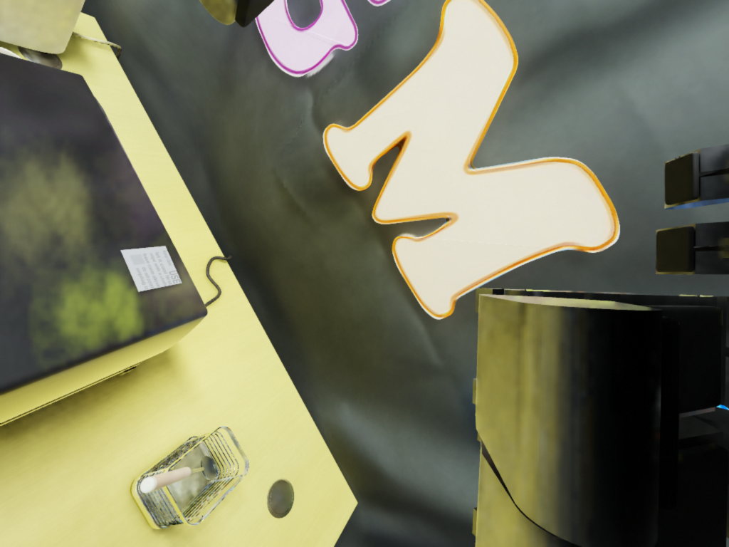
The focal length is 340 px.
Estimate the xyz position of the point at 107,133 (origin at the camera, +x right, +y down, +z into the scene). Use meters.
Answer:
(-0.317, -0.172, 0.416)

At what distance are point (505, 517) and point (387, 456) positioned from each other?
2.156 ft

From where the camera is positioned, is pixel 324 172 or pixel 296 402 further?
pixel 296 402

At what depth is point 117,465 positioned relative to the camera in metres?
0.448

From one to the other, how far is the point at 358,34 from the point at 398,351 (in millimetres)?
530

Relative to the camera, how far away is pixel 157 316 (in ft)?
1.216

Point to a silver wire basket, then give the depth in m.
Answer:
(177, 493), 0.478 m

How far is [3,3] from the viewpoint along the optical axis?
0.507 meters

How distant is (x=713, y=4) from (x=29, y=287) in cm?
69.7

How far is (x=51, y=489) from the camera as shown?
394mm

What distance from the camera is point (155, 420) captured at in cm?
50.4

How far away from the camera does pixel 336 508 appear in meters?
0.681

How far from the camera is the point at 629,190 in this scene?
0.389m

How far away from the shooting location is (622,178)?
1.277ft

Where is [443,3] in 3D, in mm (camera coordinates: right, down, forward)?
(100, -339, 425)

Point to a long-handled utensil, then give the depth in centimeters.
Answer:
(207, 464), 50.0 centimeters

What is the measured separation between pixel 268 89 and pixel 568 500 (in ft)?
2.475

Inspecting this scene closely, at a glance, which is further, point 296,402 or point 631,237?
point 296,402

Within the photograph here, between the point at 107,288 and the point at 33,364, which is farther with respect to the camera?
the point at 107,288
